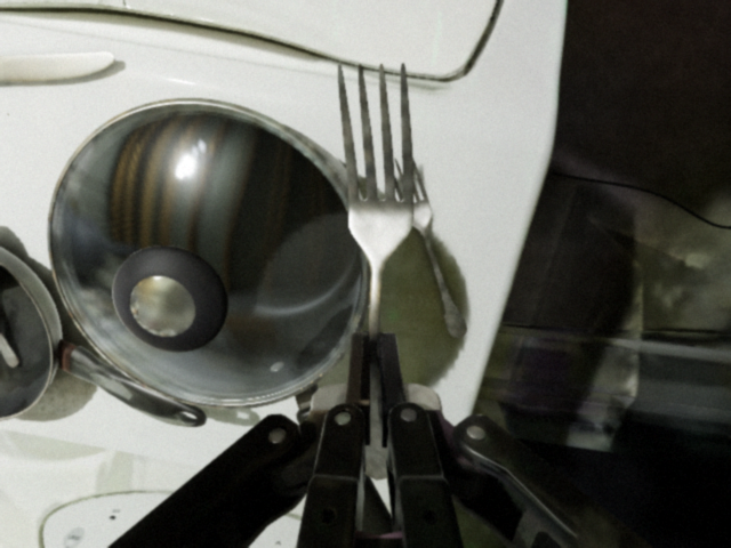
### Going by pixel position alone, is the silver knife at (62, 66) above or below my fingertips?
above

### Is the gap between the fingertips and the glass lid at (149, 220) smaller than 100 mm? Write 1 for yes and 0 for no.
0

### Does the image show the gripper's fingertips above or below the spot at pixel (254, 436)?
above

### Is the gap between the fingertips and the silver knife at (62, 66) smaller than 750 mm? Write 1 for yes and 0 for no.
1

